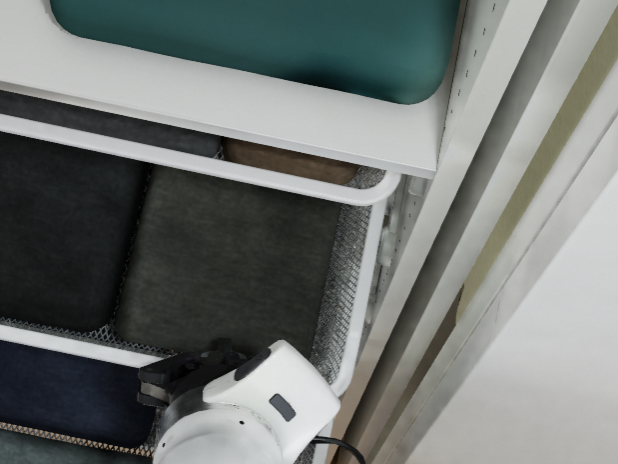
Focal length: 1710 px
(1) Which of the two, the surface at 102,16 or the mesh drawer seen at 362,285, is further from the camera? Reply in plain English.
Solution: Farther: the mesh drawer seen at 362,285
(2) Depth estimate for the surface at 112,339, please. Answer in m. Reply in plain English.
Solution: 1.50 m or so.
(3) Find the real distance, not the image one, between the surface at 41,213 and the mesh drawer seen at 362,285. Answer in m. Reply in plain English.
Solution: Looks like 0.28 m.
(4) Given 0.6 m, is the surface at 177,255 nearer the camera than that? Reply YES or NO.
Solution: NO.
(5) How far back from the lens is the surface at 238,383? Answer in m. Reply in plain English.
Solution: Around 1.15 m.
